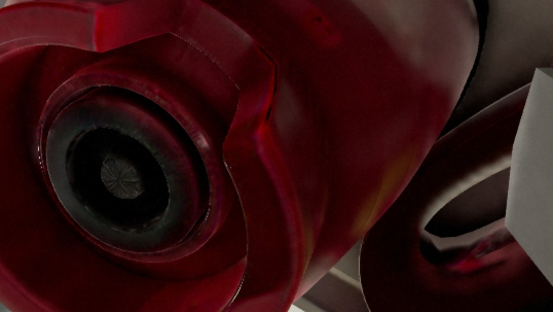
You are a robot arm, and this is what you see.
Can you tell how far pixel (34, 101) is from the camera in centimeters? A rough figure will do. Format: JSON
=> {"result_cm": 20}
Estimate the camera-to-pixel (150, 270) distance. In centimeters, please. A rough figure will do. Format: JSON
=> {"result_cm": 22}
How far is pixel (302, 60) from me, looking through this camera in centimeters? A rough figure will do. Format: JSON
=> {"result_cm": 18}
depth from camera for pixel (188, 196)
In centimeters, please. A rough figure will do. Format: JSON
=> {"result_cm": 18}
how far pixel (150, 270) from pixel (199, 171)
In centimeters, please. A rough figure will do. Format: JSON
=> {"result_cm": 6}
